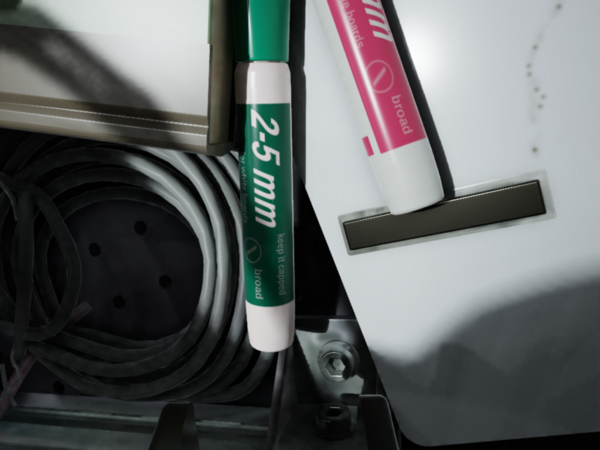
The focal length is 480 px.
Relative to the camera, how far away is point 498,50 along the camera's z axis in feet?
0.418

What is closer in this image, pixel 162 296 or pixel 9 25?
pixel 9 25

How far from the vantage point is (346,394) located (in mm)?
188

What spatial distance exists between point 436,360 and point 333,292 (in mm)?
49

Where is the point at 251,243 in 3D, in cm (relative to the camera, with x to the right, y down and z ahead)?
(-1.6, 0.6, 15.4)

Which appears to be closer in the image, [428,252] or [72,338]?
[428,252]

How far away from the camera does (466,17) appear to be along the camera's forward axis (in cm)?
12.9

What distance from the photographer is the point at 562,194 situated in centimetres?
12.8

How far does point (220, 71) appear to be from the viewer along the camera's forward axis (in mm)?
142

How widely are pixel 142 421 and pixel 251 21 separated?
0.529ft

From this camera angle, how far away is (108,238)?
20.9cm

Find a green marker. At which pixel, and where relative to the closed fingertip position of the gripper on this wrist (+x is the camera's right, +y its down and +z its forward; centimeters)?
(266, 212), offset (-0.5, -5.3, 3.2)

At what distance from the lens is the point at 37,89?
13.9cm

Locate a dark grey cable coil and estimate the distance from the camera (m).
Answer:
[215,321], 0.175 m

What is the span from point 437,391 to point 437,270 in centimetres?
4.1

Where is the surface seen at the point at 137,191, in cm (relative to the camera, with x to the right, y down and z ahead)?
(-6.6, -1.4, 19.6)

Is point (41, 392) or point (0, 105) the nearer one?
point (0, 105)

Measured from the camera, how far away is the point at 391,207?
0.439 feet
